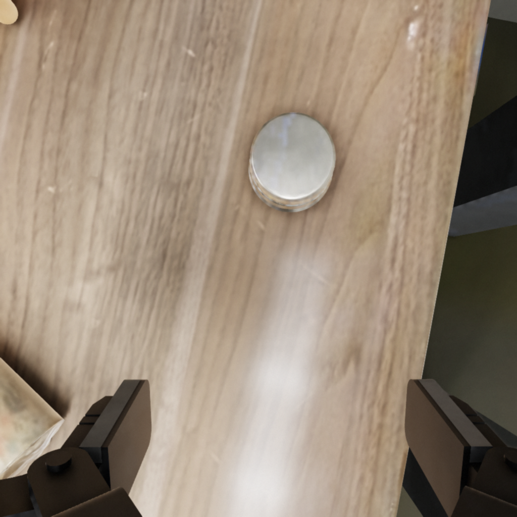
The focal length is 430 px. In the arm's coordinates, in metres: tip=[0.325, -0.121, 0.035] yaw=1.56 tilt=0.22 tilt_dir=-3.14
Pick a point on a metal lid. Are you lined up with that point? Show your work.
Metal lid: pixel (296, 152)
Spot straight below the gripper: (272, 362)
Error right in the image ≈ 0.011 m
Error up in the image ≈ 0.095 m
Image right, in the arm's axes = (cos(yaw), sin(yaw)) = (cos(1.56), sin(1.56)) = (0.011, 1.000)
Image up, in the arm's axes = (-sin(yaw), cos(yaw)) = (-1.000, 0.011)
Move = error right · image right + error up · image up = 0.011 · (0.011, 1.000) + 0.095 · (-1.000, 0.011) = (-0.095, 0.012) m
New position = tip + move = (0.325, -0.121) + (-0.095, 0.012) = (0.230, -0.109) m
Distance to move = √((-0.095)² + 0.012²) = 0.096 m
Lined up (within 0.02 m)? 0.096 ≥ 0.02, so no
